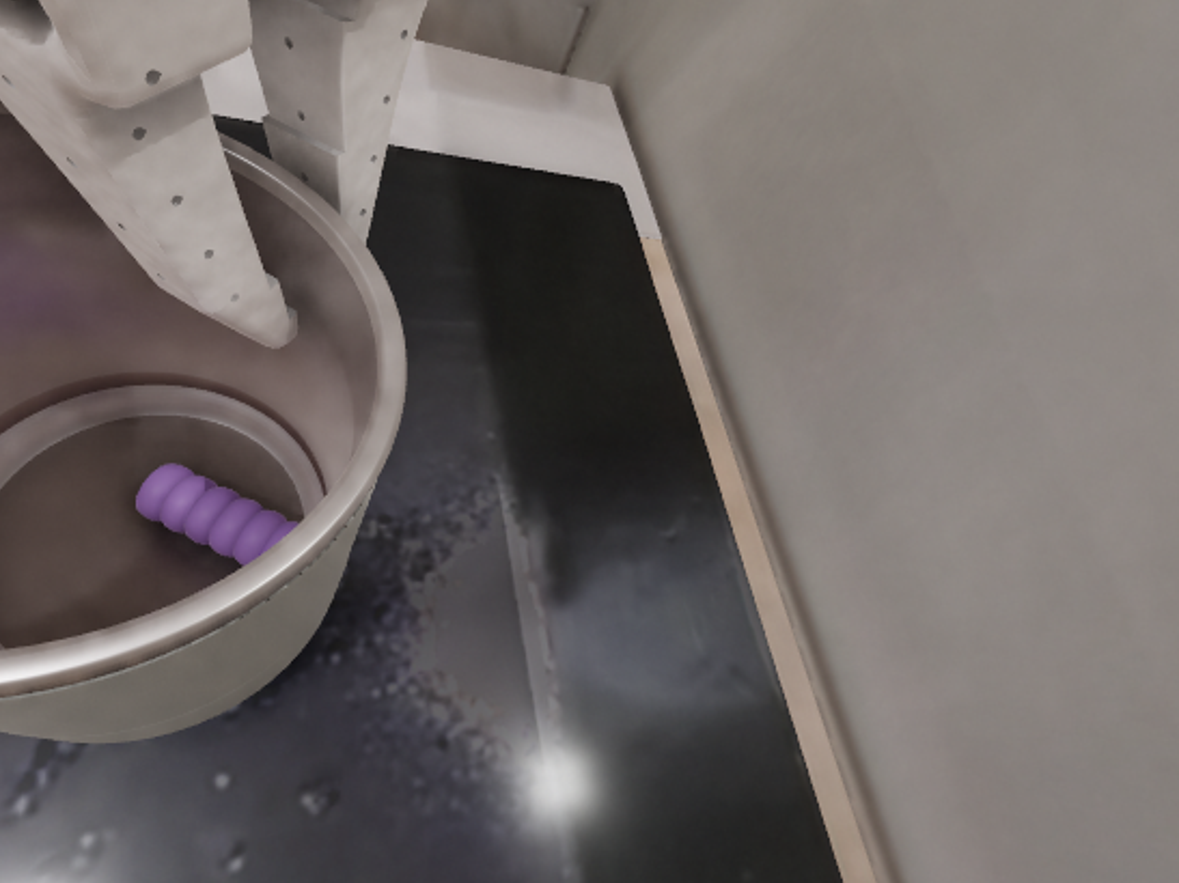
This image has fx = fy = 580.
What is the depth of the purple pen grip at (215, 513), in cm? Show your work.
Physical span ~ 1.4 cm
Endpoints: (200, 544), (228, 489)
Apparent span = sqrt((228 - 200)**2 + (544 - 489)**2) = 62 px
Distance = focal length * physical span / apparent span = 580 * 1.4 / 62 = 13.1 cm
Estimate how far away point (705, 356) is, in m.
0.30
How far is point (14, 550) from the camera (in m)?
0.13
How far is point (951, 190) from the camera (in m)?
0.19
